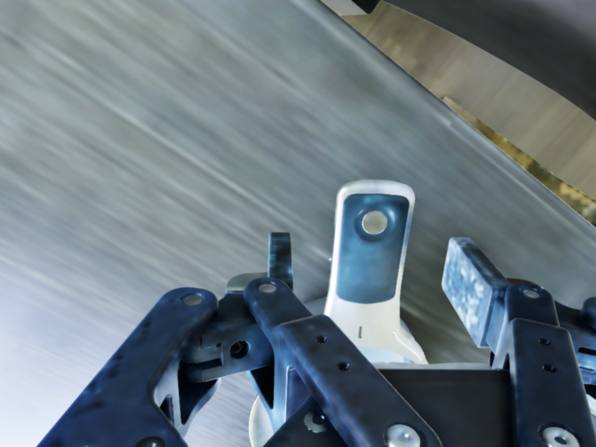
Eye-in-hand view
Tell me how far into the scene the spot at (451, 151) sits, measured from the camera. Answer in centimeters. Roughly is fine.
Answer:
Somewhere near 20 cm.
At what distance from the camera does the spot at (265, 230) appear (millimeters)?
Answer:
I'd estimate 209 mm.
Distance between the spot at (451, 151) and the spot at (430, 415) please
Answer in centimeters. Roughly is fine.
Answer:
Approximately 14 cm.
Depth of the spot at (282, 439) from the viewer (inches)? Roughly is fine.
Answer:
3 in, roughly.
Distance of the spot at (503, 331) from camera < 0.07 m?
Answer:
no
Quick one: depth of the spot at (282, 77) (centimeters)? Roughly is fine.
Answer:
The spot at (282, 77) sits about 18 cm away.
